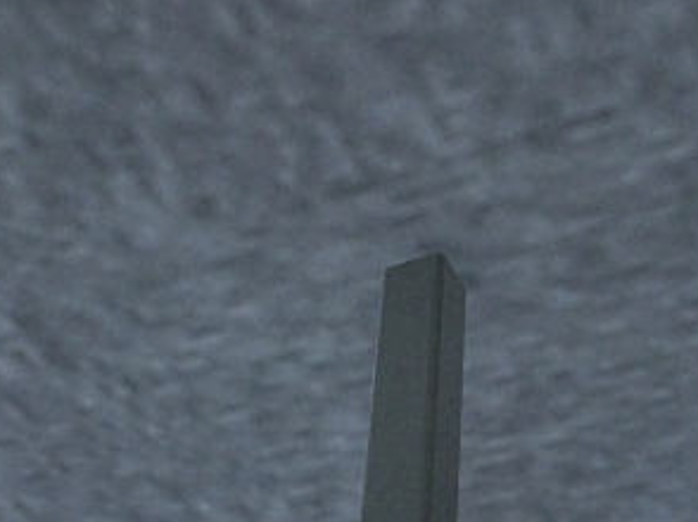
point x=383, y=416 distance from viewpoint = 871 mm
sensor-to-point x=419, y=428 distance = 850 mm
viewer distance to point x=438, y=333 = 907 mm
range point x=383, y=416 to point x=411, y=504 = 76 mm
